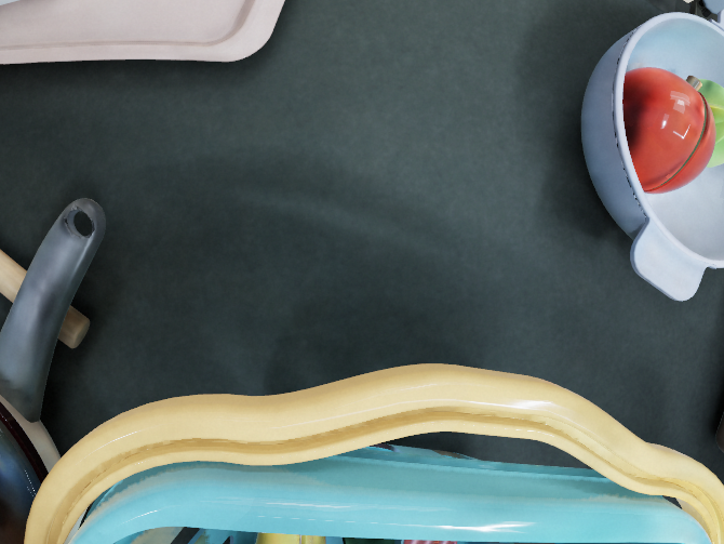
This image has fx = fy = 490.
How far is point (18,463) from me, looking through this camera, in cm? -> 14.8 cm
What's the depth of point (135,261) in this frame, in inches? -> 7.8 in
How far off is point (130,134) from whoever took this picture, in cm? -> 19.6 cm
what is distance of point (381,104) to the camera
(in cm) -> 20.9 cm
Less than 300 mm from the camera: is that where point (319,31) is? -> Yes
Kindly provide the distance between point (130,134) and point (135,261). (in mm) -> 55 mm
